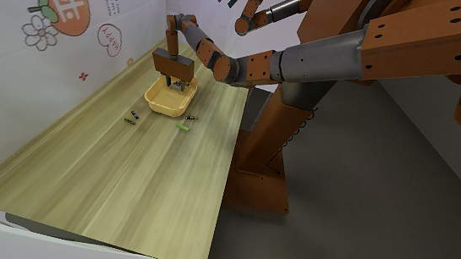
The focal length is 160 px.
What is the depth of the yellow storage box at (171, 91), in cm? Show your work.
Physical span: about 17.5 cm
Opposite edges: (155, 82), (190, 102)
Span in pixels = sqrt((190 - 155)^2 + (102 - 82)^2) = 40 px
Distance = focal length * physical span / span in pixels = 160 * 17.5 / 40 = 70.0 cm
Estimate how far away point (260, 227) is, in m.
1.146
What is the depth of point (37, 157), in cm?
47.4
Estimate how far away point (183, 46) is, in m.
1.044
